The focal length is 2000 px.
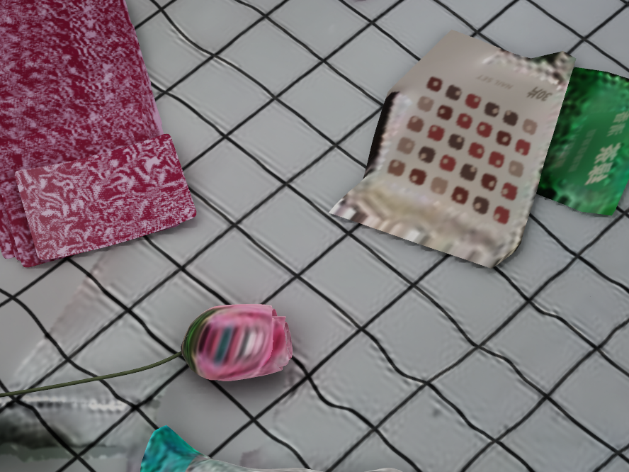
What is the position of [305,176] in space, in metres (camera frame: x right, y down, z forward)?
(-0.005, -0.032, 1.096)

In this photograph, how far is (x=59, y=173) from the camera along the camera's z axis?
1091mm

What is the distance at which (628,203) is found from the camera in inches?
42.52

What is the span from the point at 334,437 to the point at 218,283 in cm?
11.2

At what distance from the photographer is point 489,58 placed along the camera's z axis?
3.723ft

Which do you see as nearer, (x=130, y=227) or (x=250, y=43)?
(x=130, y=227)

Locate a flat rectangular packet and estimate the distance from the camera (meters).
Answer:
(447, 142), 1.102 meters

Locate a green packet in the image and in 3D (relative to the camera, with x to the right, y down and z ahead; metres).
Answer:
[579,156], at (0.145, -0.043, 1.096)

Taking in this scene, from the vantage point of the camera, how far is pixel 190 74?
1.140 metres

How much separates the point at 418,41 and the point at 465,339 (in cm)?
20.3

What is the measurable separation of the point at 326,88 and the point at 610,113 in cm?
16.0

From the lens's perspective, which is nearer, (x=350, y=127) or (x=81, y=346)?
(x=81, y=346)

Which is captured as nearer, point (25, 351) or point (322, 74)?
point (25, 351)

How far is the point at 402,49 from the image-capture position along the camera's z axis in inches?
45.14

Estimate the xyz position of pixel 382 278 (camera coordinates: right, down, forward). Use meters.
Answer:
(0.036, 0.023, 1.056)

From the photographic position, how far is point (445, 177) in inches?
42.81

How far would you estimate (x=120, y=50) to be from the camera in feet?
3.758

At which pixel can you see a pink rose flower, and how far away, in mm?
(261, 344), 994 mm

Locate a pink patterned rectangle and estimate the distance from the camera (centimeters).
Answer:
(78, 192), 108.6 centimeters

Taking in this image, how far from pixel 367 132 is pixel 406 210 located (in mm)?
61

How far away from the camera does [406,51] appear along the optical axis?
1.146 meters
